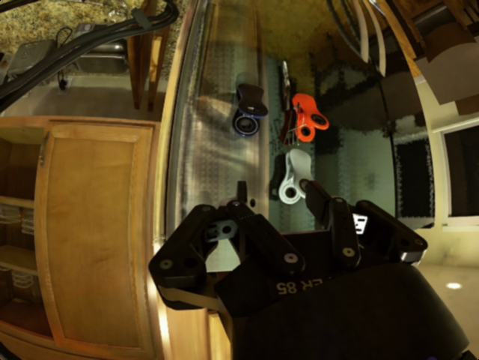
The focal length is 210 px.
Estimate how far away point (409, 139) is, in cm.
44.3
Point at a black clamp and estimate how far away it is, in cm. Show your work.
Pixel: (246, 107)
Endpoints: (237, 108), (268, 113)
Size in the image = sqrt((268 - 237)**2 + (113 - 108)**2) = 31 px
True size ~ 3.3 cm
Distance = focal length * true size / size in the image = 210 * 3.3 / 31 = 22.4 cm
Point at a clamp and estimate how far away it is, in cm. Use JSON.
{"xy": [293, 174], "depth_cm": 23.9}
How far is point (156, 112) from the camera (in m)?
0.958
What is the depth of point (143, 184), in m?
0.605
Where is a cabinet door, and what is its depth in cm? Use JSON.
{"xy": [89, 179], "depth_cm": 54.5}
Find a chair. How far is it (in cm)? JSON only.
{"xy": [430, 49], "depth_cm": 67.6}
